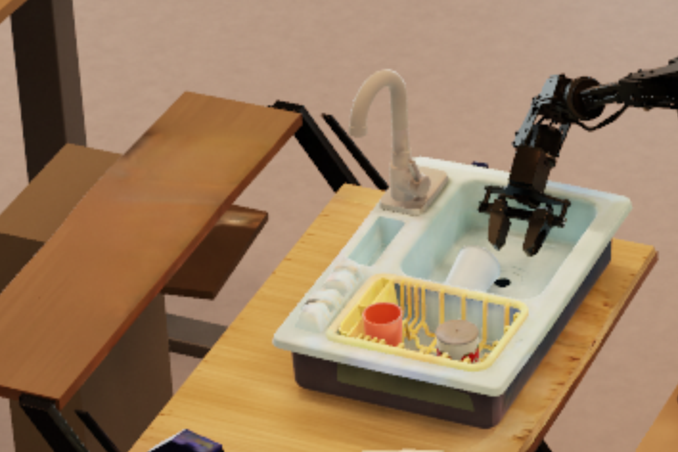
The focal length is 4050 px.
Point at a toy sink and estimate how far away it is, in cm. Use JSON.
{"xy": [449, 200], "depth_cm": 452.2}
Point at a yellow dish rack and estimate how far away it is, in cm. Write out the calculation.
Pixel: (362, 297)
Edges: (346, 305), (511, 339)
Apparent size = √((511 - 346)² + (339 - 305)²) = 168 px
Physical size ≈ 18.8 cm
Distance from the camera = focal length · physical size / apparent size = 4050 · 18.8 / 168 = 453.2 cm
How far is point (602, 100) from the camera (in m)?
4.38
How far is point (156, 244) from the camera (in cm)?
449.6
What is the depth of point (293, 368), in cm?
436.9
